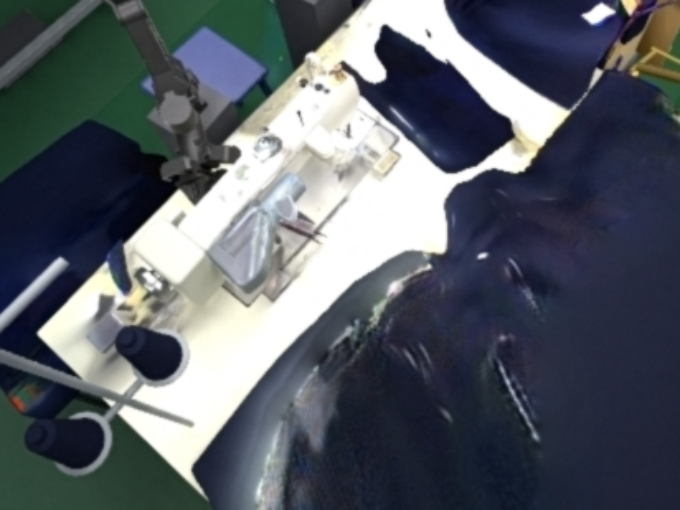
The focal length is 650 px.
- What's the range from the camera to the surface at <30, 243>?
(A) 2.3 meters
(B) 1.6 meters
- (B) 1.6 meters
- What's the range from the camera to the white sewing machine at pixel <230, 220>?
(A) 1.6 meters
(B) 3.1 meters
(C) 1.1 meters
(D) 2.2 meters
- (C) 1.1 meters
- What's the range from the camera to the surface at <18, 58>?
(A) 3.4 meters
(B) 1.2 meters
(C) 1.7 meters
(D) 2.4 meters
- (D) 2.4 meters
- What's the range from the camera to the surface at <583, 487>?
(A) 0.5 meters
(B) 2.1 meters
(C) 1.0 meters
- (C) 1.0 meters
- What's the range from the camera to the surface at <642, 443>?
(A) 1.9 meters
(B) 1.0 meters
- (B) 1.0 meters
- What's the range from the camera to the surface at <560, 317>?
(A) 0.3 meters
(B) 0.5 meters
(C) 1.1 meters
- (C) 1.1 meters
